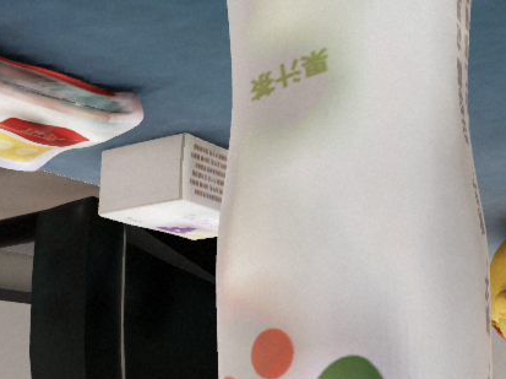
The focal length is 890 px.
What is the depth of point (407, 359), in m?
0.170
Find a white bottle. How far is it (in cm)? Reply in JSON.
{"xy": [330, 309], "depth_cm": 17.2}
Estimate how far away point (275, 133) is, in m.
0.190
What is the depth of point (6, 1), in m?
0.337
